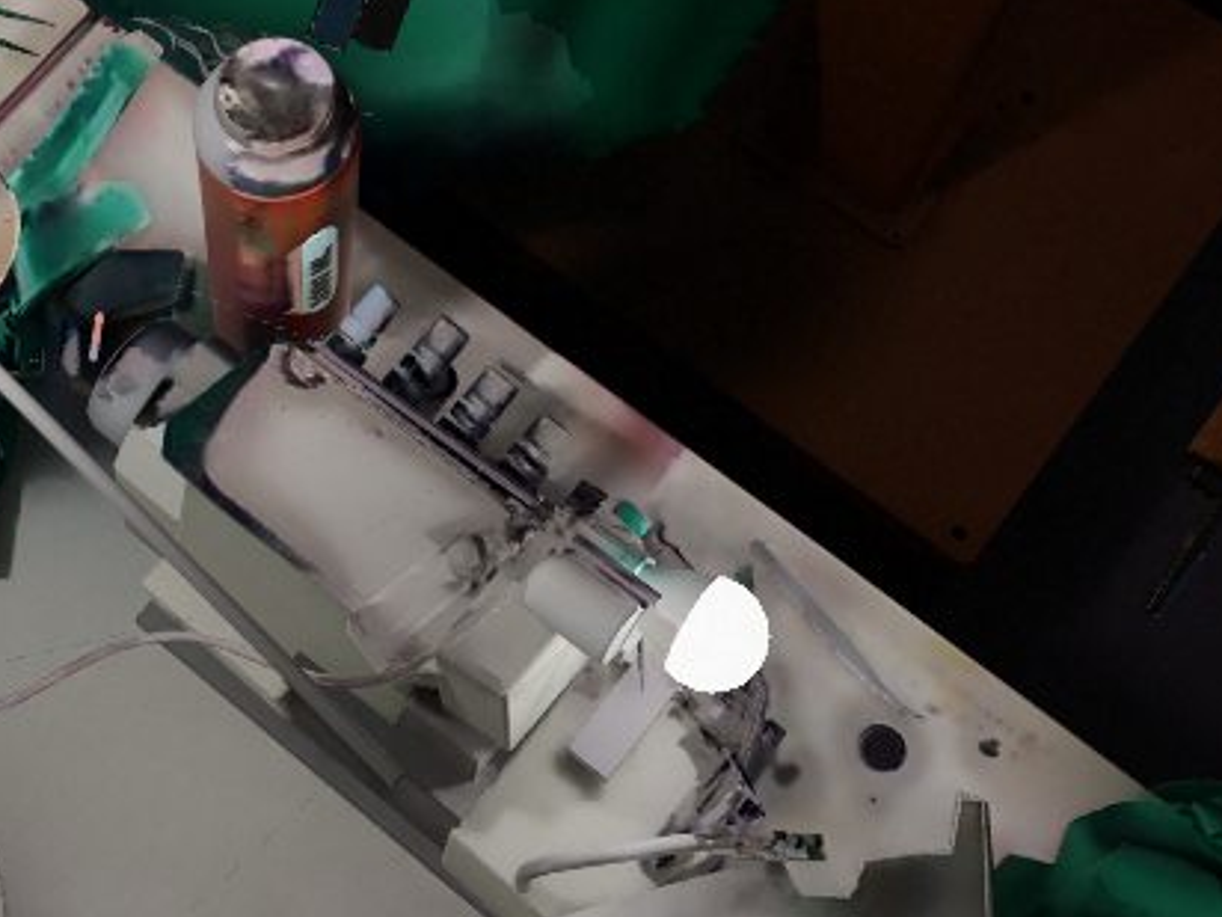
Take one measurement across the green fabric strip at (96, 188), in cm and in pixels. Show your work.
Real size ≈ 8.7 cm
Edge pixels: (38, 143), (145, 225)
Apparent size = √((145 - 38)² + (225 - 143)²) = 135 px
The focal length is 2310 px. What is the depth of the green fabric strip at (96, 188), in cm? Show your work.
Distance = focal length × real size / apparent size = 2310 × 8.7 / 135 = 148.9 cm
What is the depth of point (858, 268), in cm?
193.6
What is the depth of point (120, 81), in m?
1.475
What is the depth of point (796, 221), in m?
1.957
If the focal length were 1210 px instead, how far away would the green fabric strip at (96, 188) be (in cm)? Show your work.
Distance = focal length × real size / apparent size = 1210 × 8.7 / 135 = 78.0 cm
